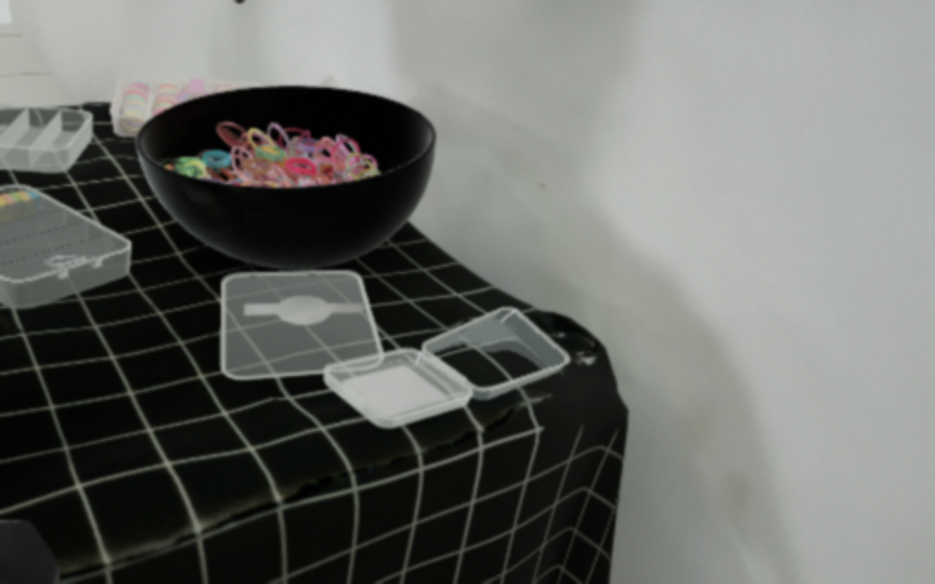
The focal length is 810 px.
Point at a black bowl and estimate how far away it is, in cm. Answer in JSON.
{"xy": [344, 214], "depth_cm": 44.6}
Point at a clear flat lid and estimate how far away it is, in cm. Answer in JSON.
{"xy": [311, 312], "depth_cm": 45.7}
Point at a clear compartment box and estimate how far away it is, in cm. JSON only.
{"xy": [31, 249], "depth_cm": 47.9}
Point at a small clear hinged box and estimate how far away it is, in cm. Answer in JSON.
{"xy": [382, 396], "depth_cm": 37.2}
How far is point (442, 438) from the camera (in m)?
0.375
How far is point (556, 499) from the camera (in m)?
0.451
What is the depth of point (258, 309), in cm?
45.4
